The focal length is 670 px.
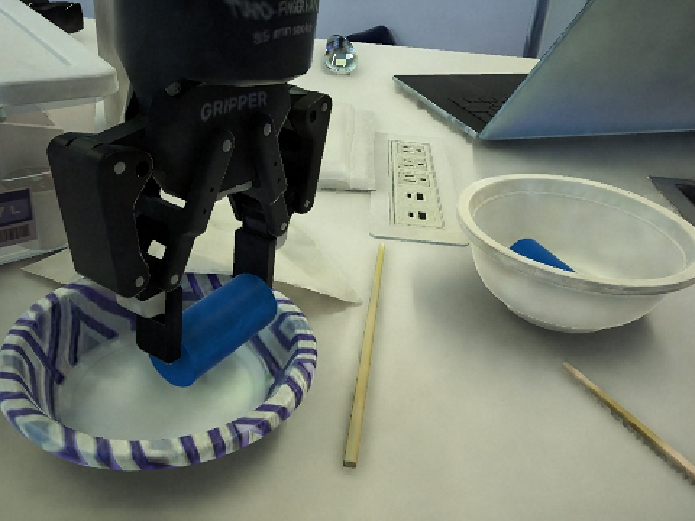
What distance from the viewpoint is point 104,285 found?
247 millimetres

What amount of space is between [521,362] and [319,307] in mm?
128

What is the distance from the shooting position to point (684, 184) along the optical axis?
673 mm

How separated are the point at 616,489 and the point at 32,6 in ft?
3.134

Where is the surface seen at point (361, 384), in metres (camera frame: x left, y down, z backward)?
(-0.007, 0.066, -0.360)

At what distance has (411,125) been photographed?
765 millimetres

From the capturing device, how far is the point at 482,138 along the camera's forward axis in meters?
0.717

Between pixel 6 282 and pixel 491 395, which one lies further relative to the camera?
pixel 6 282

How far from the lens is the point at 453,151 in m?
0.702

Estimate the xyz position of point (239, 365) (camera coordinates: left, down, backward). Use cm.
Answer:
(5.9, 5.7, -36.5)

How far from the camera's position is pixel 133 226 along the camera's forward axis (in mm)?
236

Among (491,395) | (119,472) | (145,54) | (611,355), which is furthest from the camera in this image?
(611,355)

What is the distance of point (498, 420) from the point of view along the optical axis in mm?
353

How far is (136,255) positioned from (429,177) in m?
0.423

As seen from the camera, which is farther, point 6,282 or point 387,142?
point 387,142

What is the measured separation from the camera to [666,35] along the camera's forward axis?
611 mm

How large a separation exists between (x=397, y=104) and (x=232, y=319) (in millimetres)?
575
